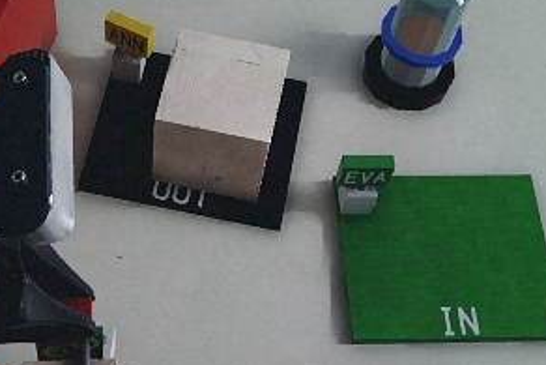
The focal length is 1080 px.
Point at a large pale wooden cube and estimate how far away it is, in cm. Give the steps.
Pixel: (232, 88)
Endpoints: (199, 190), (232, 39)
Span in the image = sqrt((232 - 199)^2 + (190 - 39)^2) = 155 px
Actual span: about 11.0 cm
Depth = focal length * actual span / span in the image = 1080 * 11.0 / 155 = 76.6 cm
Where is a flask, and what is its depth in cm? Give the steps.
Pixel: (399, 53)
Endpoints: (379, 34), (456, 53)
Span in the image = sqrt((456 - 379)^2 + (53 - 34)^2) = 79 px
Actual span: about 5.8 cm
Depth = focal length * actual span / span in the image = 1080 * 5.8 / 79 = 79.3 cm
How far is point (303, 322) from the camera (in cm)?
75.2
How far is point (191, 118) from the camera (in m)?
0.723
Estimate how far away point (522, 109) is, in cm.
84.9
